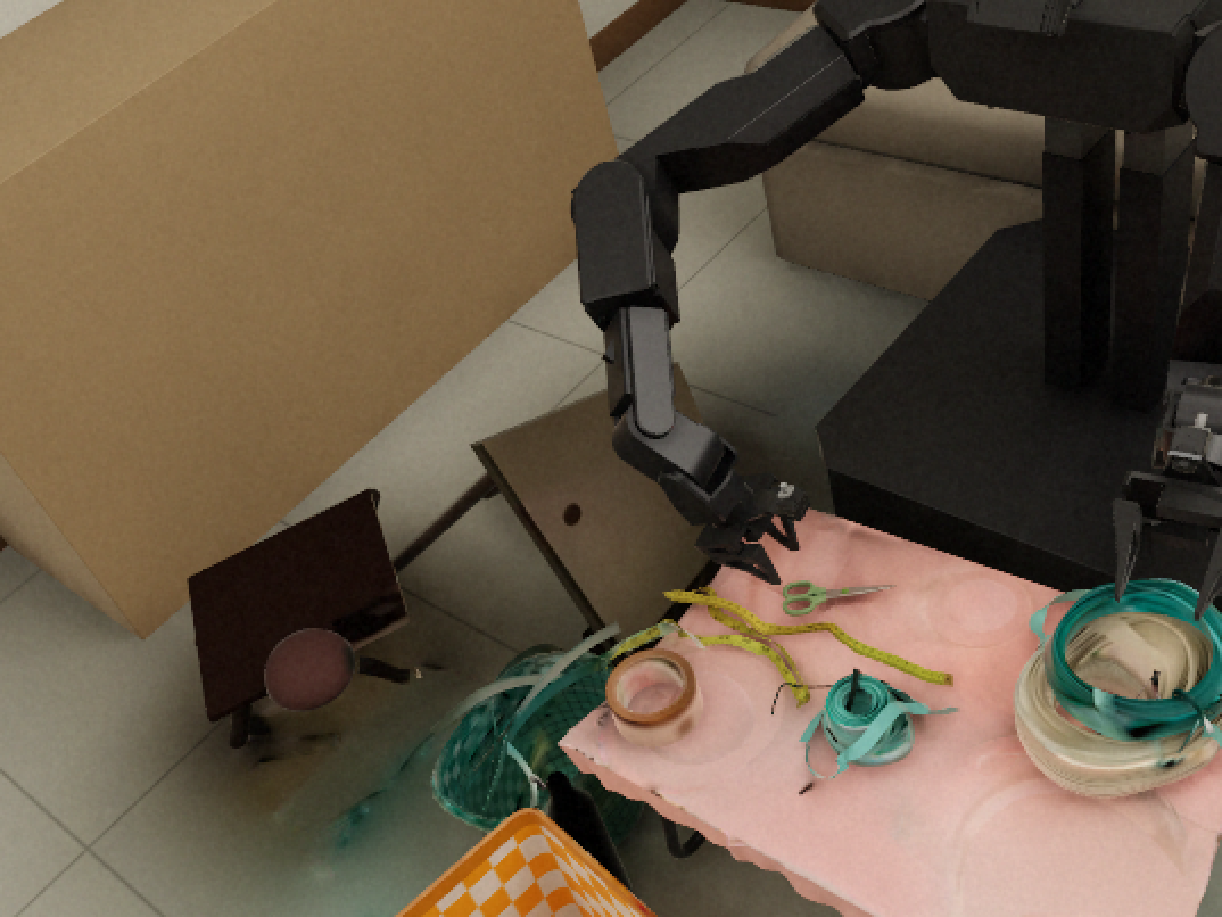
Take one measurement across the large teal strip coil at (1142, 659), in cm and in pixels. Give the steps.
Real size ≈ 17.5 cm
Edges: (1106, 737), (1179, 582)
Size in the image = √((1179 - 1106)² + (737 - 582)²) = 171 px
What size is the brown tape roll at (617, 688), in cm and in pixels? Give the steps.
Real size ≈ 10.9 cm
Edges: (637, 653), (671, 743)
Size in the image = √((671 - 637)² + (743 - 653)²) = 96 px
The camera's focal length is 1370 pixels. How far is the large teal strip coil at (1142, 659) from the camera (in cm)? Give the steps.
Depth = focal length × real size / size in the image = 1370 × 17.5 / 171 = 140.2 cm
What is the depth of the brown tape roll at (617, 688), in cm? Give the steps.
Depth = focal length × real size / size in the image = 1370 × 10.9 / 96 = 155.6 cm
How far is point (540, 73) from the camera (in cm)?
249.4
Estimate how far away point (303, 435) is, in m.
2.372
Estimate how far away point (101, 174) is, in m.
1.933
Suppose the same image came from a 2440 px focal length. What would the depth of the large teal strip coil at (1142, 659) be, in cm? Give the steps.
Depth = focal length × real size / size in the image = 2440 × 17.5 / 171 = 249.7 cm
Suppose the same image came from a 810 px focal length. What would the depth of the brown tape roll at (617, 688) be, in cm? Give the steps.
Depth = focal length × real size / size in the image = 810 × 10.9 / 96 = 92.0 cm
